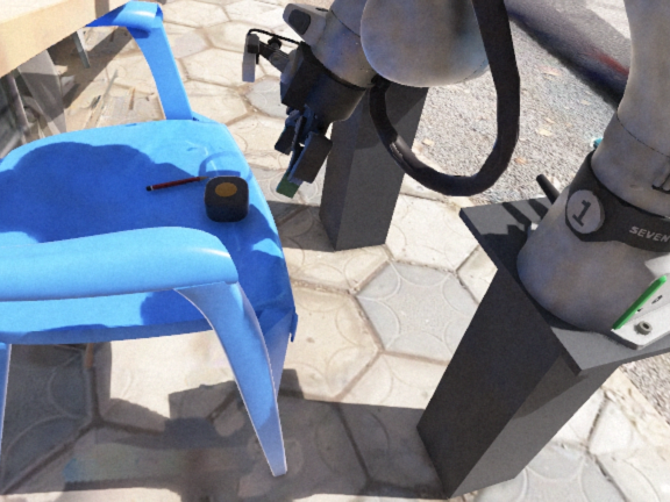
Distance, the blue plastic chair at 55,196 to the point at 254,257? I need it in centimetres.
About 30.3 cm.
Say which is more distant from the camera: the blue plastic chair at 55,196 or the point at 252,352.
The blue plastic chair at 55,196, I'd say.
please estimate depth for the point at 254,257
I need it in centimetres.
The point at 254,257 sits about 67.4 cm away.
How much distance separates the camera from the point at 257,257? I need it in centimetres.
Approximately 67.5 cm.
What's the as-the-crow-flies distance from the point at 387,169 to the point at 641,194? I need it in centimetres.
Looks like 73.3 cm.
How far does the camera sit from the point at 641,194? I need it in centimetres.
Maybe 45.0 cm.
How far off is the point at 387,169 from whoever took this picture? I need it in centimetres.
115.6 cm from the camera.
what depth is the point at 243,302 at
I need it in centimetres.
About 49.9 cm.
